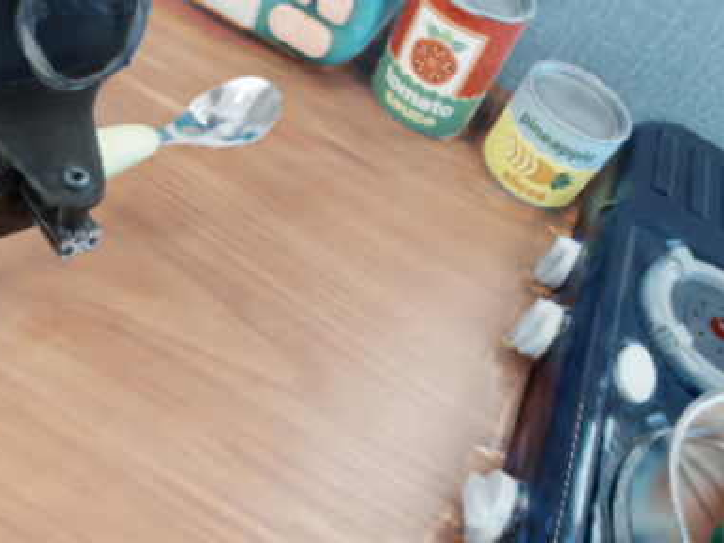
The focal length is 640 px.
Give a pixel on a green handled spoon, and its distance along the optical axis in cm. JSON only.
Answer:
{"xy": [253, 112], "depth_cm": 26.9}

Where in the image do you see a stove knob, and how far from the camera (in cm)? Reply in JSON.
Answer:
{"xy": [481, 494], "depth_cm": 23.0}

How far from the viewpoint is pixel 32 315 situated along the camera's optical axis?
24.0cm

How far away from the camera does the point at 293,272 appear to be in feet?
0.95

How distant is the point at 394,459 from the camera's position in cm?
25.2

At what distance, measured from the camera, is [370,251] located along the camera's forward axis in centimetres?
31.1

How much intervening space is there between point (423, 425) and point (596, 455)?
69mm

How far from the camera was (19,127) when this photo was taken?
155 millimetres

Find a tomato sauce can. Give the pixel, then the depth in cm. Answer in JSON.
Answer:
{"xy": [444, 51], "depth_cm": 33.5}

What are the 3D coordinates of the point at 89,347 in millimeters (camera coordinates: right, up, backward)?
(-100, -28, -239)

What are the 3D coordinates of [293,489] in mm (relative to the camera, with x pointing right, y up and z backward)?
(-25, -79, -232)

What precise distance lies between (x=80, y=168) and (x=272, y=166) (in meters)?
0.17

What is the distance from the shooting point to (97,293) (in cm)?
25.3

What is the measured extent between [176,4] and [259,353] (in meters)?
0.23

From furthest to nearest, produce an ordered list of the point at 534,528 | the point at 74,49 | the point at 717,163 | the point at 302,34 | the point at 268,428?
the point at 717,163, the point at 302,34, the point at 268,428, the point at 534,528, the point at 74,49

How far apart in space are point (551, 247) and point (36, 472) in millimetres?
238

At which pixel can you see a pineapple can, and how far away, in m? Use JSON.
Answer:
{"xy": [572, 114], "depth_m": 0.351}

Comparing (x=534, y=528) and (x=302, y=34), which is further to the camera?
(x=302, y=34)

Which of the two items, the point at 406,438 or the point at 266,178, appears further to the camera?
the point at 266,178

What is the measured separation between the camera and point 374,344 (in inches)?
11.03

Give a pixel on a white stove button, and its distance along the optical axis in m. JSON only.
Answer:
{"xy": [634, 381], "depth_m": 0.256}

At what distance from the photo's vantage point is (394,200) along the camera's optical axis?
0.34 m
